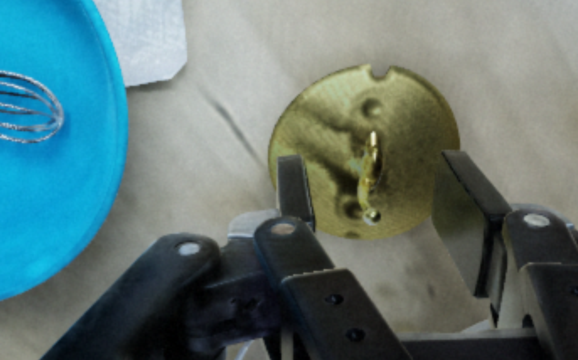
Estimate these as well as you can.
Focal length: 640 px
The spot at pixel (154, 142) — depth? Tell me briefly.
0.195 m, roughly.

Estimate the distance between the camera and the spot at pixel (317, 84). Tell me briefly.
I'd estimate 0.185 m.

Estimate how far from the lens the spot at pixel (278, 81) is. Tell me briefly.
That's 0.189 m.

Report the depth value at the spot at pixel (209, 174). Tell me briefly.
Roughly 0.201 m.

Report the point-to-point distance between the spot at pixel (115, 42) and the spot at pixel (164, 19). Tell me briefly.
Somewhere around 0.016 m.

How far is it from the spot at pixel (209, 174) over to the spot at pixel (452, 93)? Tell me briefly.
Around 0.078 m, point to point.

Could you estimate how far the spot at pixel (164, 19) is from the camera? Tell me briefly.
It's about 0.176 m away.

